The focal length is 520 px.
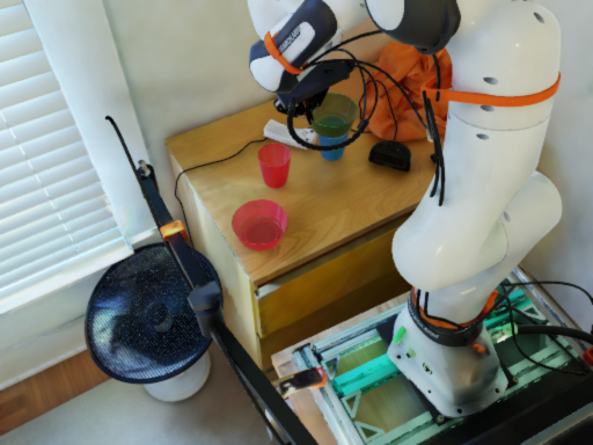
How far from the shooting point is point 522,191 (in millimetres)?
693

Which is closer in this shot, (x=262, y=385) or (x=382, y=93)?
(x=262, y=385)

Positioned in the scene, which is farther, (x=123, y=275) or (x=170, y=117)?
(x=123, y=275)

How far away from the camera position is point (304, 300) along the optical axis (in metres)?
1.231

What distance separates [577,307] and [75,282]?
4.705ft

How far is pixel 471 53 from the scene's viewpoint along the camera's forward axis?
0.533 meters

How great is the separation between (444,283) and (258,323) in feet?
2.070

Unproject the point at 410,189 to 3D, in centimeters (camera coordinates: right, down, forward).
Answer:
(26.7, -7.7, 123.0)

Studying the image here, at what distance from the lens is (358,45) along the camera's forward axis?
4.878 feet

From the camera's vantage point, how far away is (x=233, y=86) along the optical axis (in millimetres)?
1348

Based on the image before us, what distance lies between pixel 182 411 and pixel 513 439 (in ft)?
3.846

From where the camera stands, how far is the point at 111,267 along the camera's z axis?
58.77 inches

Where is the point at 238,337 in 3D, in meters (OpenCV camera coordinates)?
(-0.180, 0.354, 1.610)

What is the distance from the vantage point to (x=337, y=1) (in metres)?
0.698

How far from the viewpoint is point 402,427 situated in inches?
34.86

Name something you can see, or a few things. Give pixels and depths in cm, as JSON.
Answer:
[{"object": "green bowl", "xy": [339, 106], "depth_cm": 125.1}, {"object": "pink cup", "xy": [271, 170], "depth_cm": 116.6}, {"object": "pink bowl", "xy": [265, 223], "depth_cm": 116.3}]

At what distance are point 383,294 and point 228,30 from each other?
2.736 ft

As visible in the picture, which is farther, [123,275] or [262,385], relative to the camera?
[123,275]
